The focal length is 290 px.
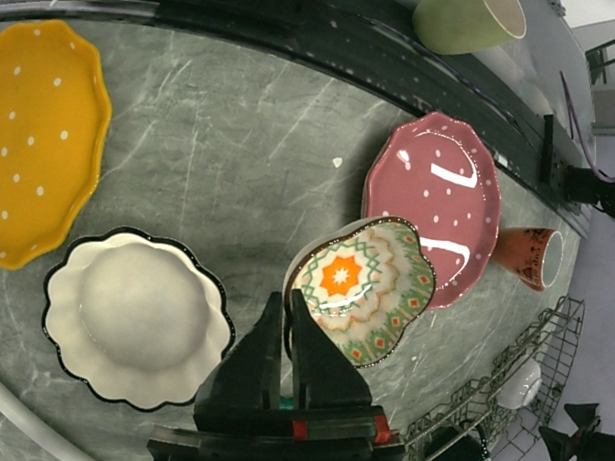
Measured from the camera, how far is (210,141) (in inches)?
8.10

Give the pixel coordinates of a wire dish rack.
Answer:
[554,391]

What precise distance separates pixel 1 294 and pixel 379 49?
1.368 ft

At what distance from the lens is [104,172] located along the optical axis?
18.0cm

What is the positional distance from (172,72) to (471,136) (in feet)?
0.94

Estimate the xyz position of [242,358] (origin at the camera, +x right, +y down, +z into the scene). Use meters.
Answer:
(-0.024, 0.047, 0.099)

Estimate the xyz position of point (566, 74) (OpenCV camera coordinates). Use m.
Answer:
(0.579, -0.351, 0.410)

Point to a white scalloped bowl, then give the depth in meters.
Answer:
[154,332], 0.202 meters

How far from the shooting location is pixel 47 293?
138mm

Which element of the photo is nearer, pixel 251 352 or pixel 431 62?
pixel 251 352

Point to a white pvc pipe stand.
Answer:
[37,435]

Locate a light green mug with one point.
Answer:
(473,29)

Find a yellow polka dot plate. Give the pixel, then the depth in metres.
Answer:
[9, 210], 0.142 metres

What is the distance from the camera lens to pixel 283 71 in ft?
0.71

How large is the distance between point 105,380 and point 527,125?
1.929 ft

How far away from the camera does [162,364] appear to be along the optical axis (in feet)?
0.68

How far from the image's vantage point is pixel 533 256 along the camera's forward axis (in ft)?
0.86

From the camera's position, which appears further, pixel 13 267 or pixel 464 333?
pixel 464 333

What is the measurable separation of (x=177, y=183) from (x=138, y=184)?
31 millimetres

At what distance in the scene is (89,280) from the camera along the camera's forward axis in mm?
179

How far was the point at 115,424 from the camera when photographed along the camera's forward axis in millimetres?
202

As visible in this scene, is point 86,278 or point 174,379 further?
point 174,379
